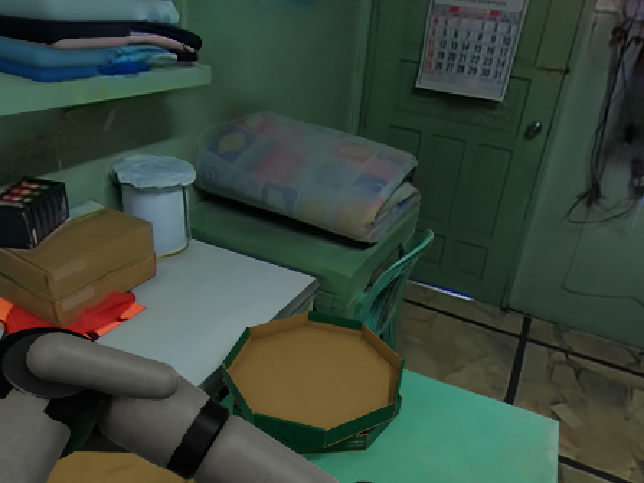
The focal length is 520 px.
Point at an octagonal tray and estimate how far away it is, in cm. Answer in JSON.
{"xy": [275, 391], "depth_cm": 94.5}
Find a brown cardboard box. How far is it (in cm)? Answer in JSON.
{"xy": [30, 302], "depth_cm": 109.4}
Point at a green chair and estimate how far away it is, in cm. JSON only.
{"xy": [370, 315], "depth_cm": 181.4}
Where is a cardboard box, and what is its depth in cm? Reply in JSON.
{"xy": [90, 257], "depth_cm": 108.9}
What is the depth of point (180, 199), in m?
1.36
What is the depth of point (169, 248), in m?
1.40
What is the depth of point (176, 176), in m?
1.31
